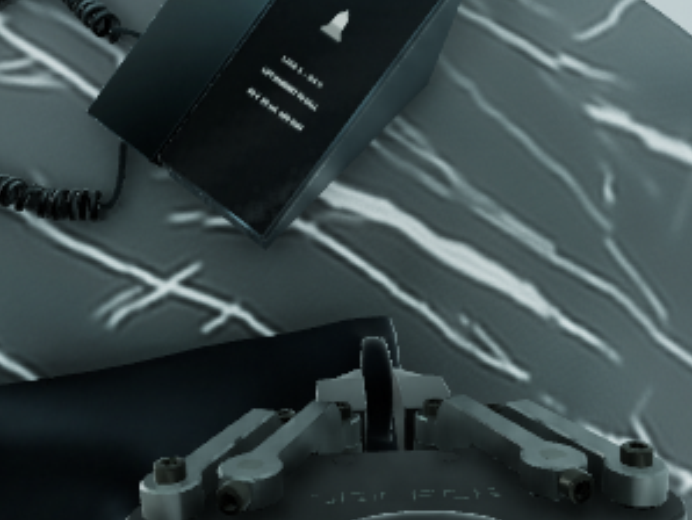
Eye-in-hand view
The spot at pixel <393, 277> sits 0.391m from the camera.
Seen from the camera, the phone handset located at <196, 40> lies at a depth of 0.382m.
The range from the camera to the spot at pixel <405, 337> is 0.375m.
